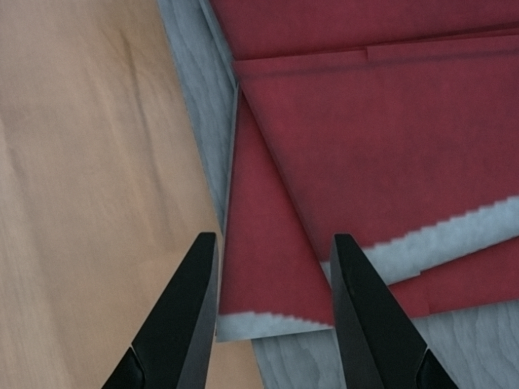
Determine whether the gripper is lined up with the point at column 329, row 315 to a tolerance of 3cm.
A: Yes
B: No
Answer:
B
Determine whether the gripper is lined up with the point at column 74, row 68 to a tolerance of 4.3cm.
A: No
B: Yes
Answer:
A
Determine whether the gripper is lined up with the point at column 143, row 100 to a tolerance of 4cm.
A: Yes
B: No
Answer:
B
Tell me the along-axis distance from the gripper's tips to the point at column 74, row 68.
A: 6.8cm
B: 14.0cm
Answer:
B
